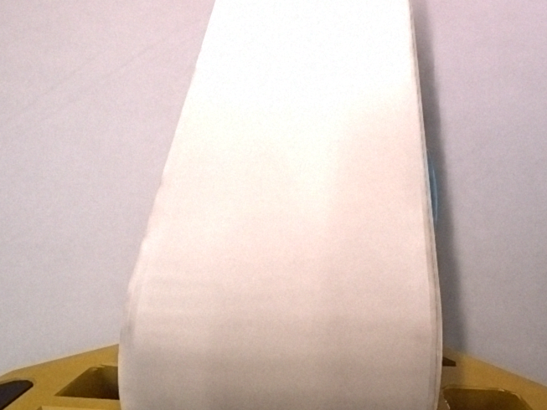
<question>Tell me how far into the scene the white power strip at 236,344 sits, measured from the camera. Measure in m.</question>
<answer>0.041 m</answer>
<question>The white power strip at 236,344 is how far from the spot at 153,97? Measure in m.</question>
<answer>0.144 m</answer>
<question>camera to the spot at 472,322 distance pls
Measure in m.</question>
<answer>0.118 m</answer>
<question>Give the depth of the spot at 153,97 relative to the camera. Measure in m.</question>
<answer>0.172 m</answer>
